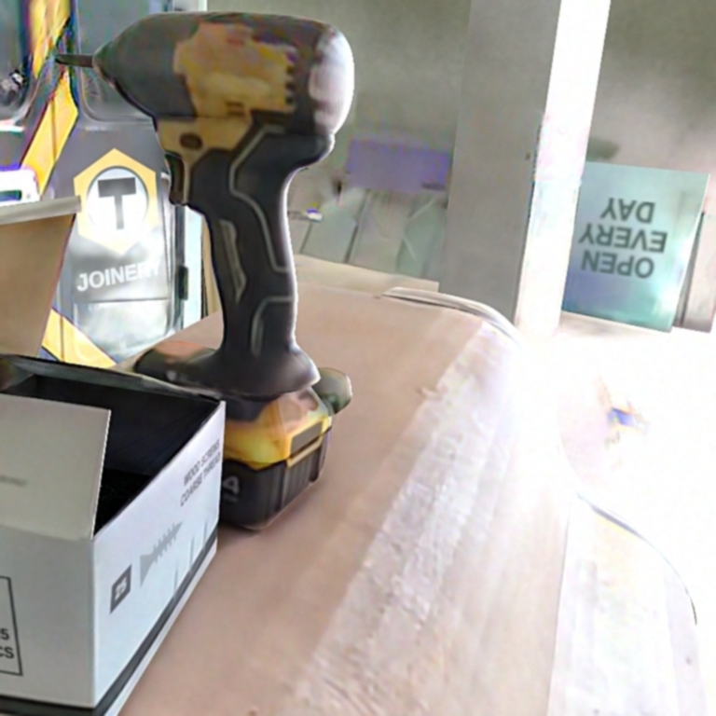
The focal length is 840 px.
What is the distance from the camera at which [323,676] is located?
0.342 meters

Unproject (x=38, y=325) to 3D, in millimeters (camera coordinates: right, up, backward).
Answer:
(-140, 14, -368)

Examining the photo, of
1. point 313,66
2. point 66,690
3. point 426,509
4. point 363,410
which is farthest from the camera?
point 363,410

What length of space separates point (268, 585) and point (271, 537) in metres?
0.039

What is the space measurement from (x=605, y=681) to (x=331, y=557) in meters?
0.349

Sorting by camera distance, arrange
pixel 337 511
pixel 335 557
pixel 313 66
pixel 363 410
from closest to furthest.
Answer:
pixel 313 66 → pixel 335 557 → pixel 337 511 → pixel 363 410

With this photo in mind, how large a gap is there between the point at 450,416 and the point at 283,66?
1.084 feet

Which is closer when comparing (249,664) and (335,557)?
(249,664)

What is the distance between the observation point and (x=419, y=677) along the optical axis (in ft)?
1.252

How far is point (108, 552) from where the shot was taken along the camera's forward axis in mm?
264

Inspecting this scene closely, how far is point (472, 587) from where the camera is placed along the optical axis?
47.5 centimetres

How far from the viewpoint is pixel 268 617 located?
0.359 meters

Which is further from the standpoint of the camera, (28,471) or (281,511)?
(281,511)

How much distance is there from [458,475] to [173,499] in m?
0.275

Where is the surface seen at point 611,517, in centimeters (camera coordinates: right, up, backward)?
(27.8, -17.6, -92.2)

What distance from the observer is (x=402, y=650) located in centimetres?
38.5

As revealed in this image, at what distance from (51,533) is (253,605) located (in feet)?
0.429

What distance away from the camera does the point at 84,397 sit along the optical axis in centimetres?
38.3

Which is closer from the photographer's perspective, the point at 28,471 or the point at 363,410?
the point at 28,471

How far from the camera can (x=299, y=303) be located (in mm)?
843

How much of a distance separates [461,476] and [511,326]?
424mm

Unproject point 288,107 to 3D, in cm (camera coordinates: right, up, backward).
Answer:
(-3.1, 11.0, -36.9)

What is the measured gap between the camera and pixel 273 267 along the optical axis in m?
0.406
